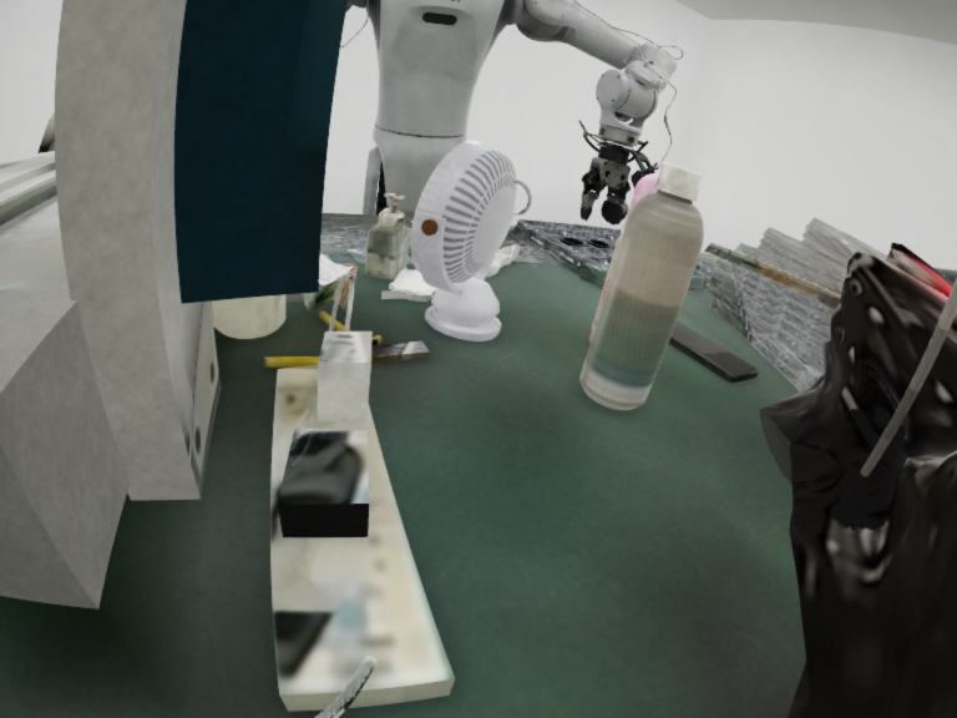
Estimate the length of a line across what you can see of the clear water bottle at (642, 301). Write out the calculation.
True size ≈ 6.8 cm
Edges: (606, 289), (679, 313)
Size in the image = sqrt((679 - 606)^2 + (313 - 289)^2) = 77 px
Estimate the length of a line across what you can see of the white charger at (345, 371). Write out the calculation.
True size ≈ 6.2 cm
Edges: (345, 331), (345, 421)
Size in the image = 421 - 331 = 90 px
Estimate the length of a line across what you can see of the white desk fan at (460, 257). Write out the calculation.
True size ≈ 20.1 cm
Edges: (442, 332), (488, 146)
Size in the image = sqrt((488 - 442)^2 + (332 - 146)^2) = 192 px
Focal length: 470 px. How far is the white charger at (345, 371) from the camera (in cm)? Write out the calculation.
Depth = focal length * true size / size in the image = 470 * 6.2 / 90 = 32.4 cm
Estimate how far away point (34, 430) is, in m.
0.123
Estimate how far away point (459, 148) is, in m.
0.424
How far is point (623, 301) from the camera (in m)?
0.391
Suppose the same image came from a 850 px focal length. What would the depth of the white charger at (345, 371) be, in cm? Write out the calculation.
Depth = focal length * true size / size in the image = 850 * 6.2 / 90 = 58.6 cm
